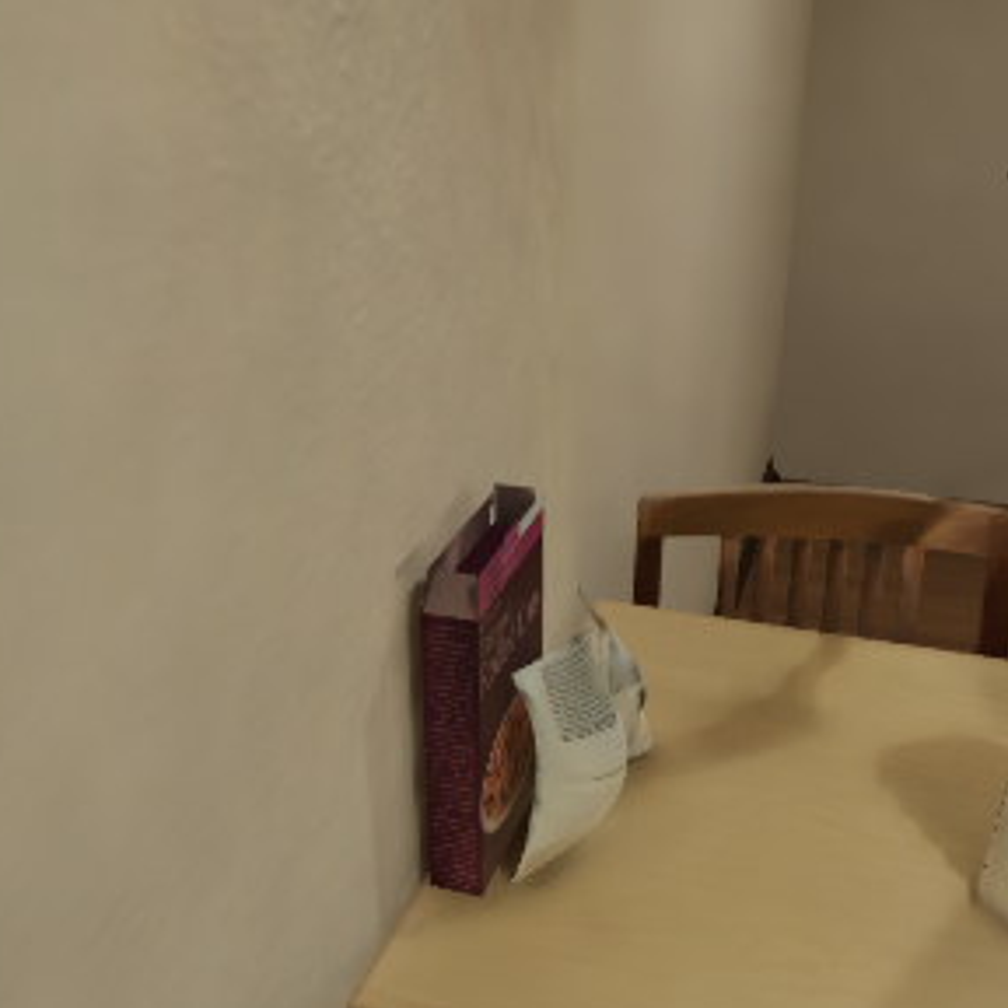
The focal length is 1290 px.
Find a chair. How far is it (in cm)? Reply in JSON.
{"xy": [757, 509], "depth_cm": 167.1}
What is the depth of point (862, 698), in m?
1.40
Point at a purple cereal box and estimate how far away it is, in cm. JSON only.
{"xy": [460, 614], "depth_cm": 101.3}
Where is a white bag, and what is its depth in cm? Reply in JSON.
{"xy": [582, 705], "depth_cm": 112.1}
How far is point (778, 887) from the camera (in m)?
1.13
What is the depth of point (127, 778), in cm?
67.1
